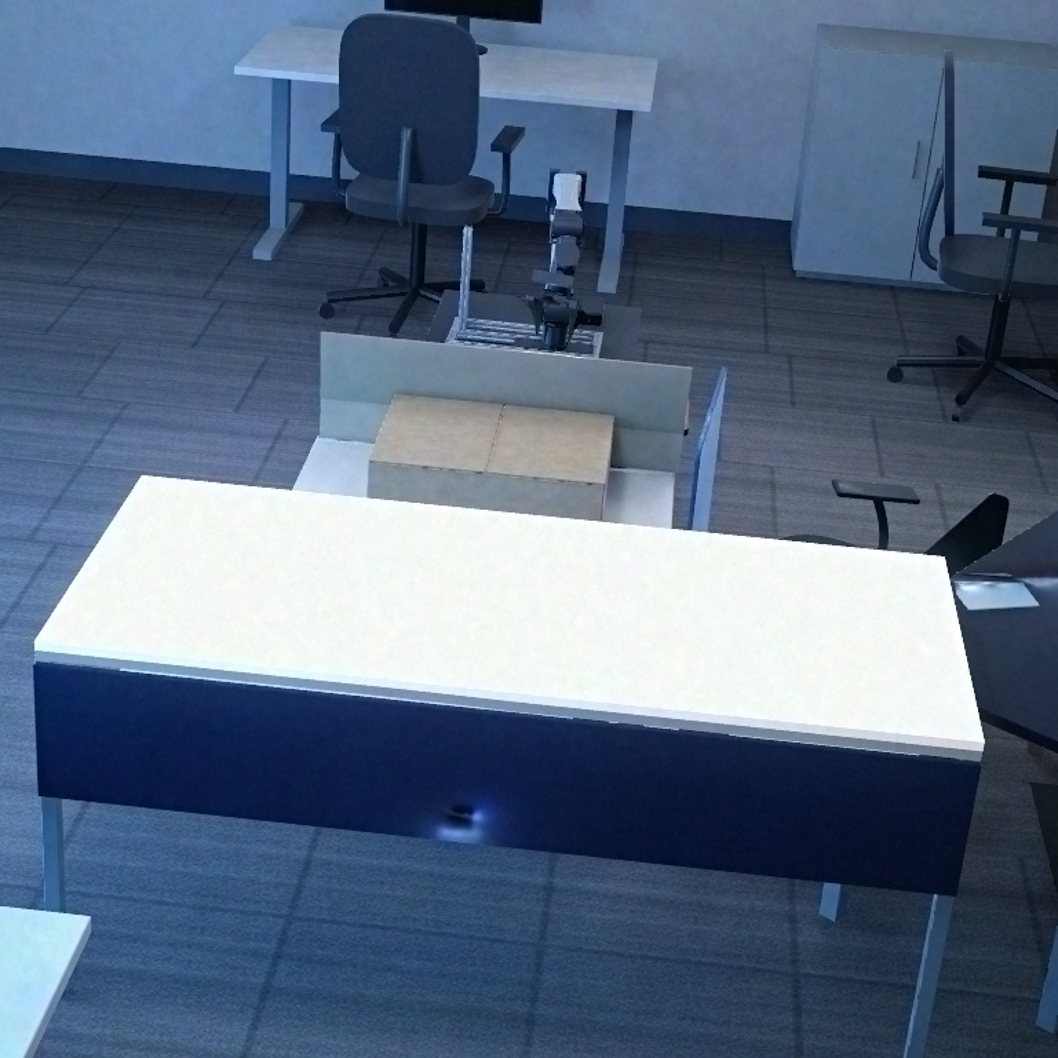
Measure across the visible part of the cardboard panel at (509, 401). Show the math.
Actual size ≈ 82.6 cm
Endpoints: (321, 383), (684, 419)
Size in pixels = √((684 - 321)² + (419 - 383)²) = 365 px
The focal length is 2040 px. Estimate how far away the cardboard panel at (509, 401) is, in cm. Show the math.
Distance = focal length × actual size / size in pixels = 2040 × 82.6 / 365 = 461.7 cm
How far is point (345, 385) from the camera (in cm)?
463.1
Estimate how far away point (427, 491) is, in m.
4.306
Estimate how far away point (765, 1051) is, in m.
3.774
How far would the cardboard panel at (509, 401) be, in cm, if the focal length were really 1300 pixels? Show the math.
Distance = focal length × actual size / size in pixels = 1300 × 82.6 / 365 = 294.2 cm
